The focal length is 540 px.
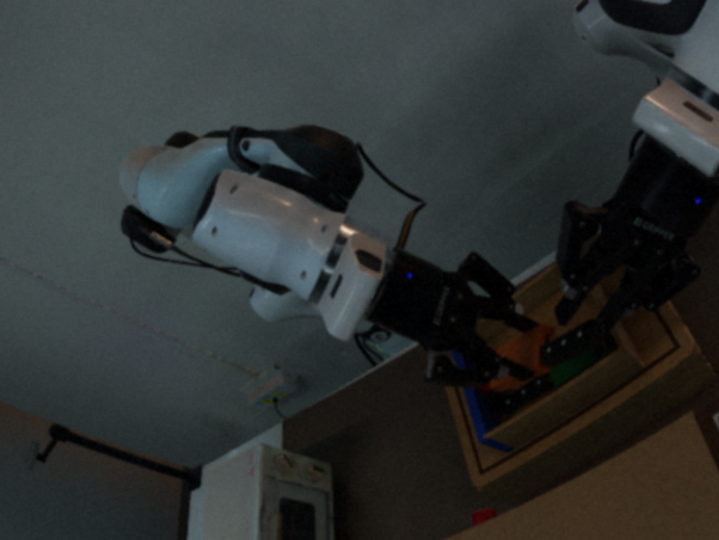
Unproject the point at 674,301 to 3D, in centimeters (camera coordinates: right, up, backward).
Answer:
(46.5, -4.4, -70.8)

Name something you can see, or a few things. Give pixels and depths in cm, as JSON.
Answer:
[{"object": "wooden drawer", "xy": [556, 459], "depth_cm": 67.1}, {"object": "knife", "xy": [506, 408], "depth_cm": 67.6}]

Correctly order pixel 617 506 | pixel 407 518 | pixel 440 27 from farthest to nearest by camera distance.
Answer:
pixel 440 27, pixel 407 518, pixel 617 506

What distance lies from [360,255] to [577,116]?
1216mm

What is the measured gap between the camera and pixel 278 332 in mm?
2063

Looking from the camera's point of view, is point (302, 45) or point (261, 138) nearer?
point (261, 138)

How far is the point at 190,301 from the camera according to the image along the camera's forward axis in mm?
1891

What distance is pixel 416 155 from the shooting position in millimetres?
1486

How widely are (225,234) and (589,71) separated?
1218mm

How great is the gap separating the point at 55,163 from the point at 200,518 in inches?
43.93

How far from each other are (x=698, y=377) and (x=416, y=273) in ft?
1.395

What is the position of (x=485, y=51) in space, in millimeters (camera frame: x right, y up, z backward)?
(317, 541, -1253)

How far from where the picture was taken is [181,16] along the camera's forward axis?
3.681 feet

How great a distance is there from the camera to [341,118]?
1381 mm

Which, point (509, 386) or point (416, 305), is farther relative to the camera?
point (509, 386)

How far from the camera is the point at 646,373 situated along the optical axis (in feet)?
1.922

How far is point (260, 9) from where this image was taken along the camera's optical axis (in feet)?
3.720

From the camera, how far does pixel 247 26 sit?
1162mm
